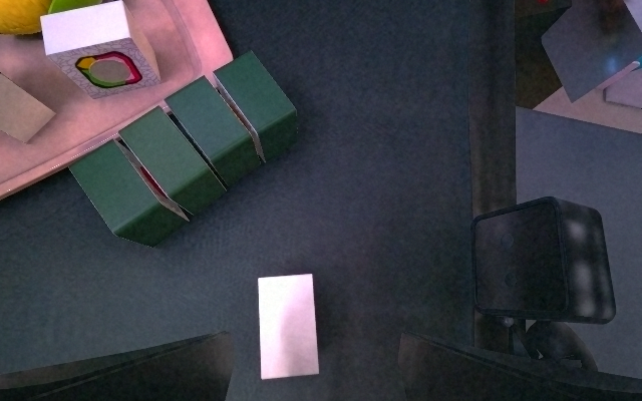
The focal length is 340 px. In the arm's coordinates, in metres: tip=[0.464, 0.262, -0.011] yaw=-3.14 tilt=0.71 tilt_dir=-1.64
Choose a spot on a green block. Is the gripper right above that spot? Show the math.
Green block: pixel (237, 152)
Going straight down, the gripper lands at: (312, 331)
Error right in the image ≈ -0.034 m
Error up in the image ≈ 0.074 m
Image right, in the arm's axes = (cos(yaw), sin(yaw)) = (cos(-3.14), sin(-3.14)) = (-1.000, -0.002)
Image up, in the arm's axes = (-sin(yaw), cos(yaw)) = (0.002, -1.000)
Move = error right × image right + error up × image up = -0.034 × (-1.000, -0.002) + 0.074 × (0.002, -1.000) = (0.034, -0.074) m
Target = tip + move = (0.464, 0.262) + (0.034, -0.074) = (0.498, 0.188) m
Distance to move = √(0.034² + (-0.074)²) = 0.081 m
Lined up (within 0.02 m)? 0.081 ≥ 0.02, so no
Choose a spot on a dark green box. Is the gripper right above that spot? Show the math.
Dark green box: pixel (108, 173)
Going straight down, the gripper lands at: (312, 331)
Error right in the image ≈ -0.084 m
Error up in the image ≈ 0.061 m
Image right, in the arm's axes = (cos(yaw), sin(yaw)) = (cos(-3.14), sin(-3.14)) = (-1.000, -0.002)
Image up, in the arm's axes = (-sin(yaw), cos(yaw)) = (0.002, -1.000)
Move = error right × image right + error up × image up = -0.084 × (-1.000, -0.002) + 0.061 × (0.002, -1.000) = (0.084, -0.061) m
Target = tip + move = (0.464, 0.262) + (0.084, -0.061) = (0.548, 0.201) m
Distance to move = √(0.084² + (-0.061)²) = 0.104 m
Lined up (within 0.02 m)? 0.104 ≥ 0.02, so no
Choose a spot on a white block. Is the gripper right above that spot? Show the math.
White block: pixel (96, 41)
Going straight down, the gripper lands at: (312, 331)
Error right in the image ≈ -0.098 m
Error up in the image ≈ 0.123 m
Image right, in the arm's axes = (cos(yaw), sin(yaw)) = (cos(-3.14), sin(-3.14)) = (-1.000, -0.002)
Image up, in the arm's axes = (-sin(yaw), cos(yaw)) = (0.002, -1.000)
Move = error right × image right + error up × image up = -0.098 × (-1.000, -0.002) + 0.123 × (0.002, -1.000) = (0.098, -0.123) m
Target = tip + move = (0.464, 0.262) + (0.098, -0.123) = (0.562, 0.139) m
Distance to move = √(0.098² + (-0.123)²) = 0.157 m
Lined up (within 0.02 m)? 0.157 ≥ 0.02, so no
